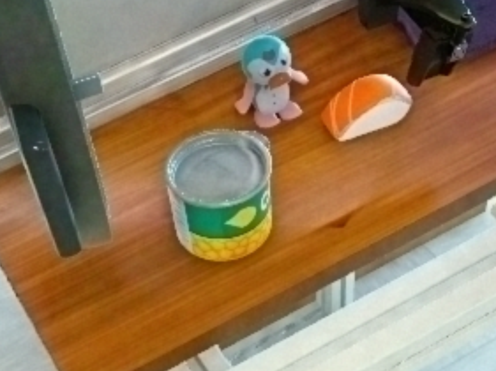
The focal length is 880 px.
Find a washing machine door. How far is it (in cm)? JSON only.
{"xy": [30, 57], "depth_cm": 29.4}
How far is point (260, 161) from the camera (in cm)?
54.5
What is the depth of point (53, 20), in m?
0.30
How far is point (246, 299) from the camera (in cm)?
53.7
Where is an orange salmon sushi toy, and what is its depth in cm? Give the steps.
Pixel: (382, 110)
Edges: (326, 126), (403, 87)
Size in pixels = √((403 - 326)² + (126 - 87)²) = 86 px
Physical size ≈ 5.7 cm
Distance = focal length · physical size / size in pixels = 880 · 5.7 / 86 = 58.3 cm
